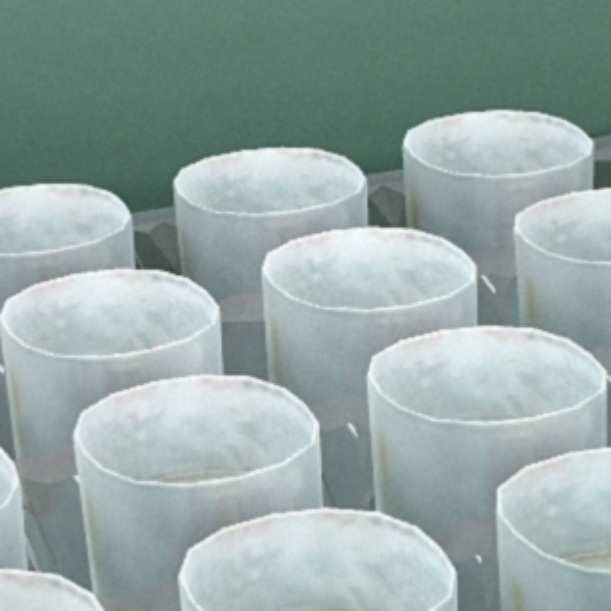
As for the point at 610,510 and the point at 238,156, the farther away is the point at 238,156.
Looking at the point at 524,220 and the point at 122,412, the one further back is the point at 524,220.
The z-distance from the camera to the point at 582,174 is 15.4 inches.
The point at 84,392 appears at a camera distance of 13.0 inches.
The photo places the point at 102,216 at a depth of 15.3 inches.
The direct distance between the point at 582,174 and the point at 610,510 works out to 4.0 inches.
